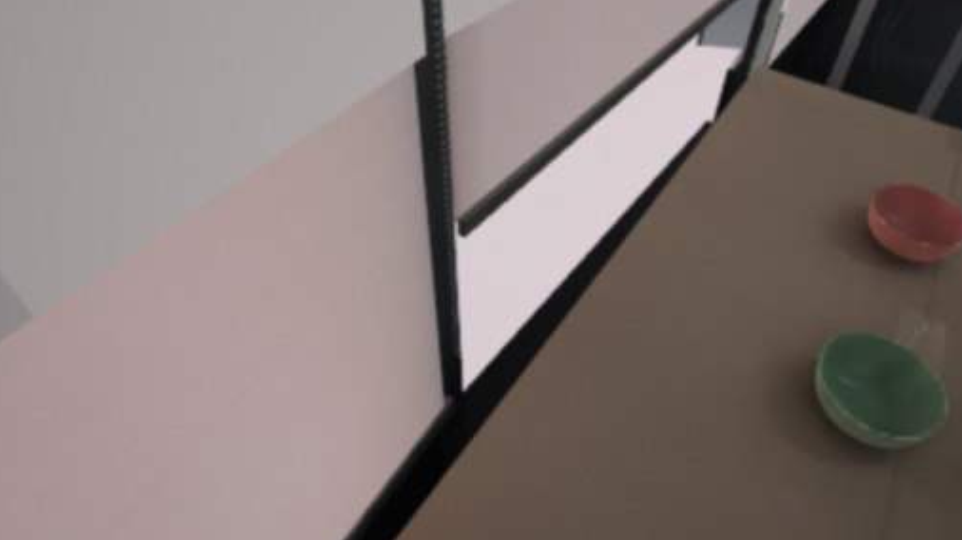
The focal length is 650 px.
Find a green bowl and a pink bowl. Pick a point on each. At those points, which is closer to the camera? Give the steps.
Green bowl: pixel (854, 369), depth ≈ 74.2 cm
Pink bowl: pixel (921, 212), depth ≈ 94.6 cm
Compare the depths: 74.2 < 94.6
Answer: green bowl
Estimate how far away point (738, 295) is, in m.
0.83
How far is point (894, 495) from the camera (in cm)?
64.9
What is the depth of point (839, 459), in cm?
67.4
